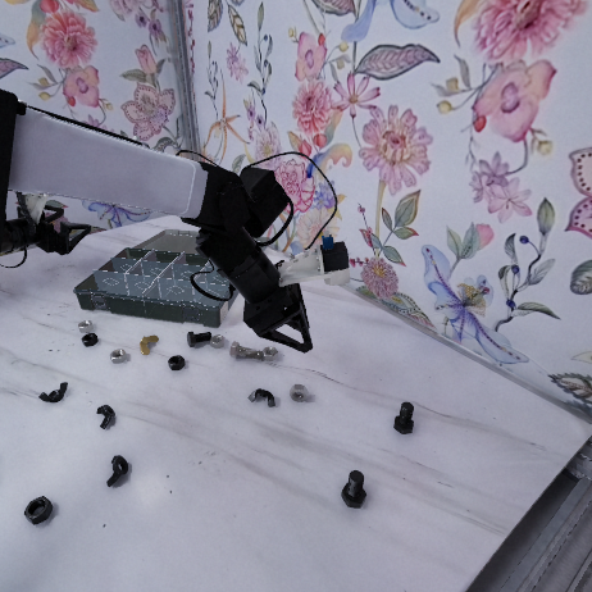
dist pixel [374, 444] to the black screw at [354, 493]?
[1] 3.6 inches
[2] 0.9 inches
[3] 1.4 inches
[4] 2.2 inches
[1] 3.6 inches

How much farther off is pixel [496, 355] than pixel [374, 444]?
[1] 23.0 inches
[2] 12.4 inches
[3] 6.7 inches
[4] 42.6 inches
[3] 6.7 inches

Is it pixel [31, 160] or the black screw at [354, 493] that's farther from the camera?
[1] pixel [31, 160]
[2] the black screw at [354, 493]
[2] the black screw at [354, 493]

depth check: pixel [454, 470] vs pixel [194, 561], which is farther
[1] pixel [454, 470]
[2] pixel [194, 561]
[1] pixel [454, 470]

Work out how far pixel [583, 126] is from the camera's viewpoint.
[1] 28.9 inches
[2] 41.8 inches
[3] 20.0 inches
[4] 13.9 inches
[3] 20.0 inches

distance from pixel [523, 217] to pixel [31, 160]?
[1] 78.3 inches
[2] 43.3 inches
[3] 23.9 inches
[3] 23.9 inches

